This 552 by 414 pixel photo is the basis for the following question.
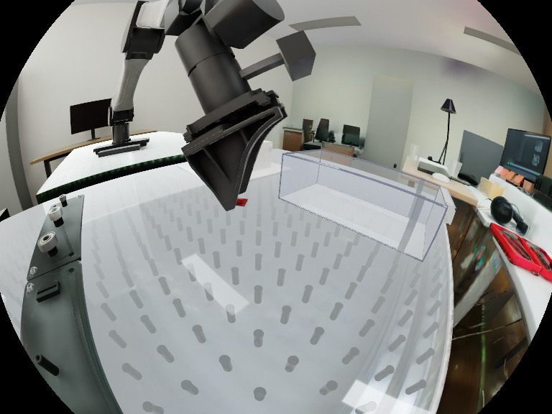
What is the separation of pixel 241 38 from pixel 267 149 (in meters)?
0.241

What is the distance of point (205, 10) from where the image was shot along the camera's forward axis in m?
0.113

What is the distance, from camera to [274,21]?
0.118 metres

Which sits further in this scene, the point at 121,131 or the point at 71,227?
the point at 121,131

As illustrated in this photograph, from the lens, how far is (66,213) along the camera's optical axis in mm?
163

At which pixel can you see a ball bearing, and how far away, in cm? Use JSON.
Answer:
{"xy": [53, 239], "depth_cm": 9.8}

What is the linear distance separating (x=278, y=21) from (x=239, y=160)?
0.140 meters

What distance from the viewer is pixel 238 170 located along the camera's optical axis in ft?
0.639

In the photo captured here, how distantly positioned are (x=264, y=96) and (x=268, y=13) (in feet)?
0.254

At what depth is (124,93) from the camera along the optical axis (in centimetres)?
35.5

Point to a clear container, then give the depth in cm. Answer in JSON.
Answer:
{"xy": [366, 190], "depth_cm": 18.1}

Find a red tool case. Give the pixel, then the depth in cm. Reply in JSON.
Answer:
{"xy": [499, 231], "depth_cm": 32.1}

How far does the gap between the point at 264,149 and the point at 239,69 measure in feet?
0.647

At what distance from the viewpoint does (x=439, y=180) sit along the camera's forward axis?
625 millimetres

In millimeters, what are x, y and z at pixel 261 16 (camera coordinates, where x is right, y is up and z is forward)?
(-12, 154, 108)

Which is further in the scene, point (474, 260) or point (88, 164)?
point (474, 260)

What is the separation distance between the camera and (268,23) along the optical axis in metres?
0.118

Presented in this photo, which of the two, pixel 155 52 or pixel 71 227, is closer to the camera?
pixel 71 227

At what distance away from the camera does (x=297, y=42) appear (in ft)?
0.400

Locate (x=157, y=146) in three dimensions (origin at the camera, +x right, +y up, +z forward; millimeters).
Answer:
(-381, 196, 544)
